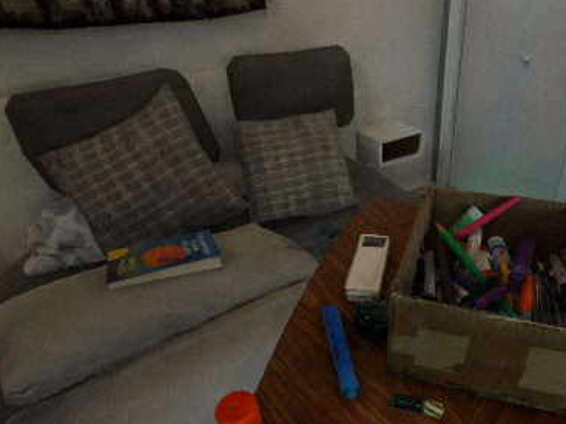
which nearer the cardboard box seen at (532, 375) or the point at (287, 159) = the cardboard box seen at (532, 375)
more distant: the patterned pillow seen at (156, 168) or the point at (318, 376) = the patterned pillow seen at (156, 168)
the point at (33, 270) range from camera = 60.4 inches
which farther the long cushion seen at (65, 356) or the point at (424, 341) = the long cushion seen at (65, 356)
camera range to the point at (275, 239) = 44.3 inches
